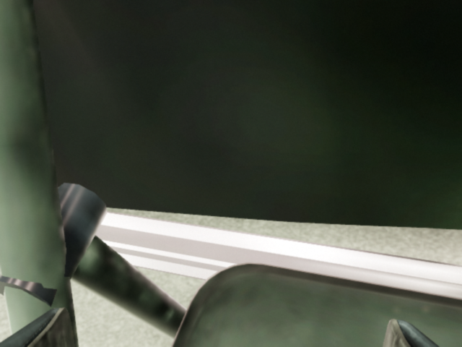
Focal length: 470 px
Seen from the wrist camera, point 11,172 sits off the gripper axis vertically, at 0.7 centimetres up.
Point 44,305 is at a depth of 16.4 centimetres.
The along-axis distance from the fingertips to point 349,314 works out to 11.3 centimetres.
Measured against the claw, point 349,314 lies right.
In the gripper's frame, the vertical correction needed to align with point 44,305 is 4.1 centimetres down.
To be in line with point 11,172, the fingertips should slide 7.0 centimetres to the left.
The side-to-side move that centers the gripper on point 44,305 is 6.5 centimetres to the left.
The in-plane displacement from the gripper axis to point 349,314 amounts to 5.9 centimetres to the right and 9.6 centimetres down.
